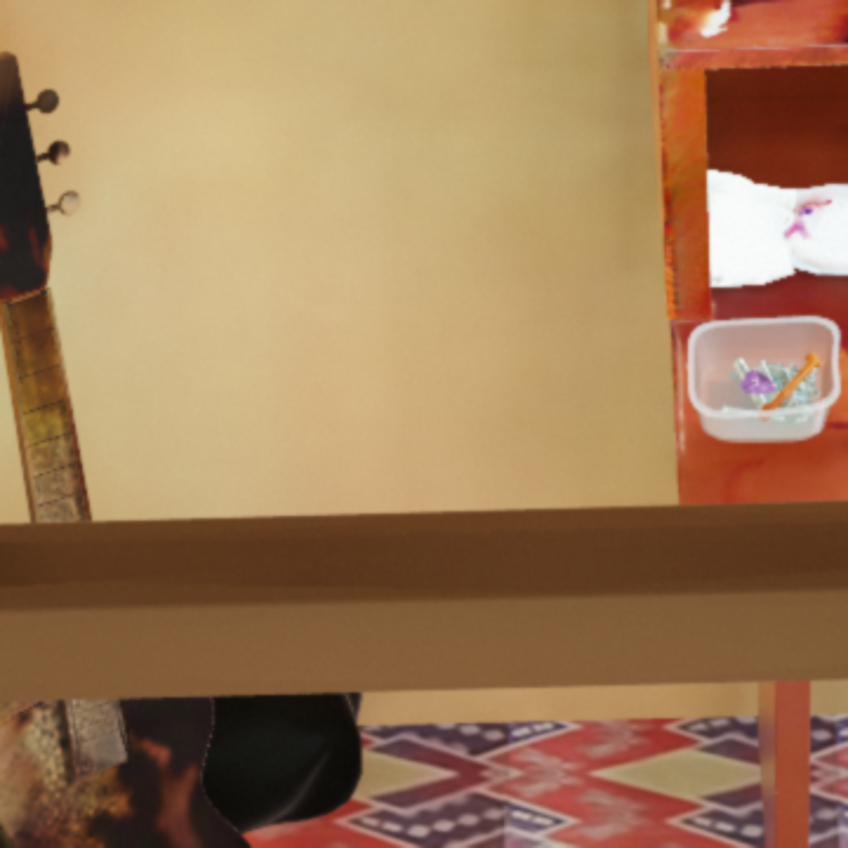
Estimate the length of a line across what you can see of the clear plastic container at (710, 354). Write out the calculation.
True size ≈ 11.6 cm
Edge pixels: (688, 379), (840, 379)
Size in the image = 840 - 688 = 152 px
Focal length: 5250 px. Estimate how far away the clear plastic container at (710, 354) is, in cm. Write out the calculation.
Distance = focal length · true size / size in the image = 5250 · 11.6 / 152 = 400.7 cm
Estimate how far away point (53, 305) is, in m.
4.431
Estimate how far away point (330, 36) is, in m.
4.447
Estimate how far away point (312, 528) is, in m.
2.181
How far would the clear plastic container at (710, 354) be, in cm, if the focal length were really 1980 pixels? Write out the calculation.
Distance = focal length · true size / size in the image = 1980 · 11.6 / 152 = 151.1 cm
